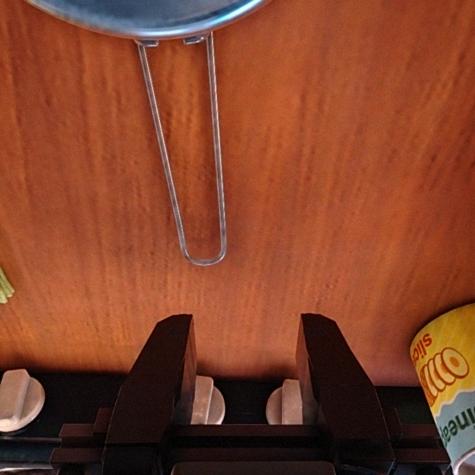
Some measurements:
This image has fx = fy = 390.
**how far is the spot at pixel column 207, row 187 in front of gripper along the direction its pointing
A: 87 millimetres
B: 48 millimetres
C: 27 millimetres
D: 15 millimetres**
C

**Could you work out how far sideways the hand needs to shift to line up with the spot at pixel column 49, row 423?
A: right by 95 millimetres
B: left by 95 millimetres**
B

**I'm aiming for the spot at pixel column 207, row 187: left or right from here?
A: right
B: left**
B

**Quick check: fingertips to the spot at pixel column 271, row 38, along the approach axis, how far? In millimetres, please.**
21 millimetres.

